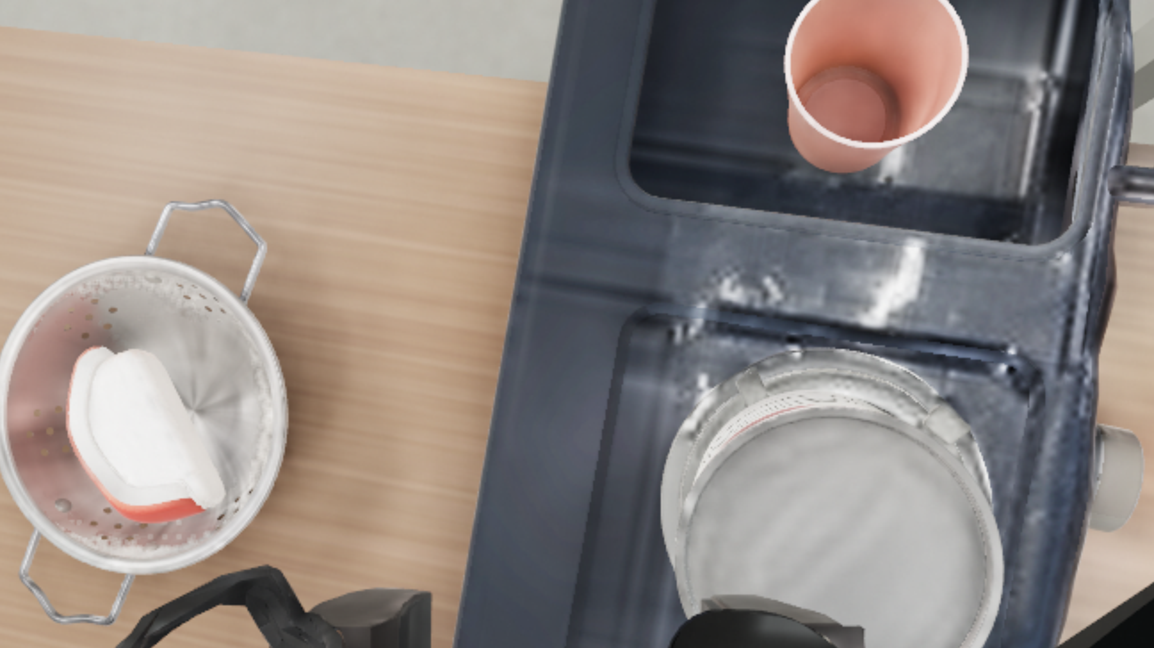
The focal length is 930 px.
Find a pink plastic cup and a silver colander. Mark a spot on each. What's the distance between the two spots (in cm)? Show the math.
Pink plastic cup: at (896, 91), depth ≈ 27.1 cm
Silver colander: at (230, 399), depth ≈ 31.5 cm
Offset in the image plane ≈ 22.9 cm
Depth offset = 31.5 - 27.1 = 4.4 cm
Total distance = √(offset in the image plane² + depth offset²) = √(22.9² + 4.4²) = 23.3 cm
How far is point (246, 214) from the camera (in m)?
0.323
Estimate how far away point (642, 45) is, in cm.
25.6
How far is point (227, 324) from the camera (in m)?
0.306
